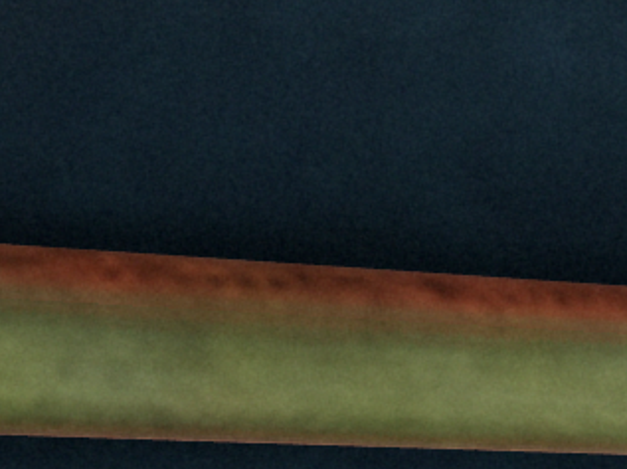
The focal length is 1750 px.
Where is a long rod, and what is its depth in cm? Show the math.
Location: (503, 365)
Edges: (310, 444), (318, 265)
Size in pixels = sqrt((318 - 310)^2 + (444 - 265)^2) = 179 px
True size: about 2.6 cm
Depth = focal length * true size / size in pixels = 1750 * 2.6 / 179 = 25.4 cm
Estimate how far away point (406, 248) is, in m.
0.273
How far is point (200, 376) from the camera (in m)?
0.238
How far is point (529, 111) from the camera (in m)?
0.273
